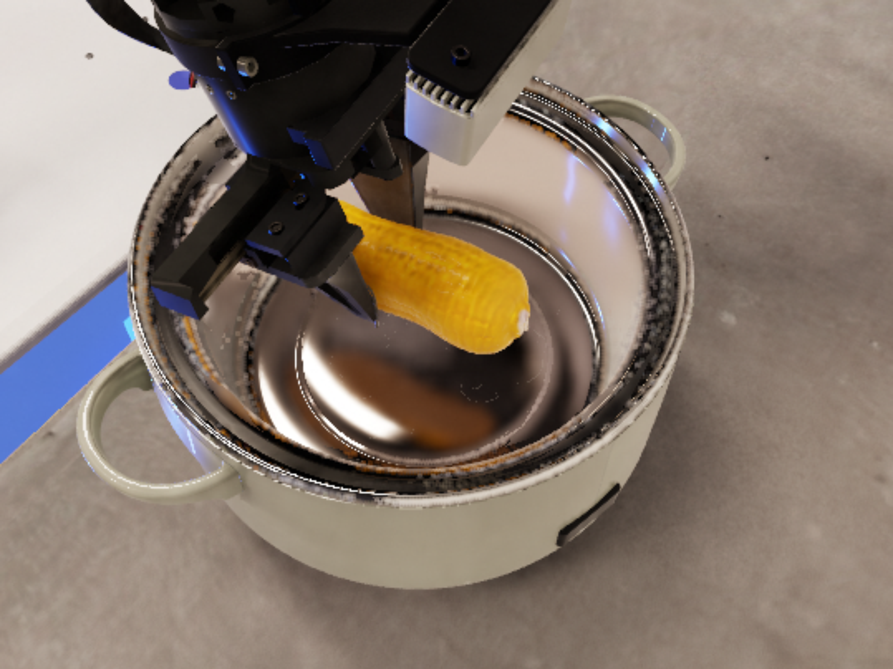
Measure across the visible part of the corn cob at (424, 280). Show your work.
Actual span ≈ 4.0 cm
Edges: (406, 319), (447, 235)
Apparent span = √((447 - 406)² + (319 - 235)²) = 93 px
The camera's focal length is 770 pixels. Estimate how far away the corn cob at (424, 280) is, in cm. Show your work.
Distance = focal length · actual span / apparent span = 770 · 4.0 / 93 = 33.1 cm
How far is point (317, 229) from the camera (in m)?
0.255
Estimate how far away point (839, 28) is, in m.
0.640
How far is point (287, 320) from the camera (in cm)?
40.5
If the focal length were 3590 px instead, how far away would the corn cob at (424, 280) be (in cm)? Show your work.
Distance = focal length · actual span / apparent span = 3590 · 4.0 / 93 = 154.4 cm
